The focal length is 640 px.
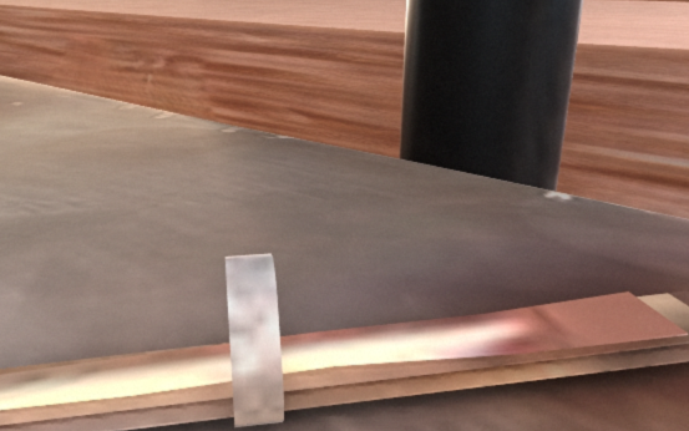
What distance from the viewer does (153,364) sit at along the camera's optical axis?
17.8 centimetres

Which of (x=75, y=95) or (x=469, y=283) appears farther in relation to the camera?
(x=75, y=95)

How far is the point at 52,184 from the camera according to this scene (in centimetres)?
34.8

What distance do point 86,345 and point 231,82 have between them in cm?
112.6

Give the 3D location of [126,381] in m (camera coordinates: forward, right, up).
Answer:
(0.170, -0.058, -0.045)

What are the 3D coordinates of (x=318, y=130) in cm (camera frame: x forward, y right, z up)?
(120.2, -4.9, 16.1)

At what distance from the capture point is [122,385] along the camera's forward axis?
16.9cm

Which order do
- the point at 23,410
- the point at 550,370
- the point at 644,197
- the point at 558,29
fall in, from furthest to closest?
the point at 644,197
the point at 558,29
the point at 550,370
the point at 23,410

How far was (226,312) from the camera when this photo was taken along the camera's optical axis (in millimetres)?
226

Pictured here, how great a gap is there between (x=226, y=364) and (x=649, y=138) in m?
0.85

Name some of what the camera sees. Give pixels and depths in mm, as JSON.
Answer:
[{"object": "silvery-white curved band", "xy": [264, 391], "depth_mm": 159}]

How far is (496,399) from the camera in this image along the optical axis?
18.4cm

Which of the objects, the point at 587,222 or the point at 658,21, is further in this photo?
the point at 658,21

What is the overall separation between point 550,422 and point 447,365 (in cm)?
3.1

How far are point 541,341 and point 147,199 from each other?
21.7 centimetres

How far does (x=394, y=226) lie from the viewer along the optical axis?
0.30 m

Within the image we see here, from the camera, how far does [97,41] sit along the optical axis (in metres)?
1.46

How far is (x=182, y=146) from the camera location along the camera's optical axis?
424 millimetres
